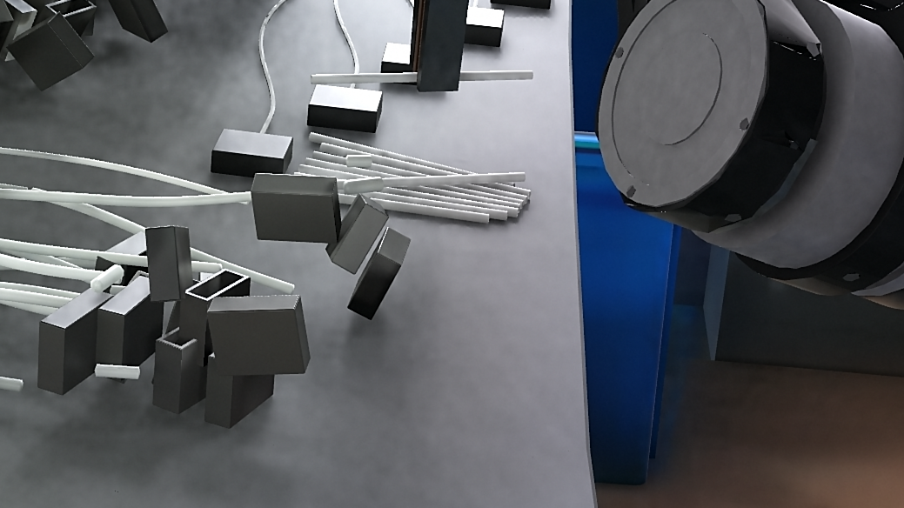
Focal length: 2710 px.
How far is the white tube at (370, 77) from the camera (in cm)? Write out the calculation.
True size ≈ 4.3 cm
Edge pixels: (310, 79), (416, 77)
Size in the image = √((416 - 310)² + (79 - 77)²) = 106 px
Distance = focal length · true size / size in the image = 2710 · 4.3 / 106 = 109.9 cm
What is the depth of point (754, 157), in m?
0.781
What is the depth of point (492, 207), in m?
1.081
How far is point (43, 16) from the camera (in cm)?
117.0
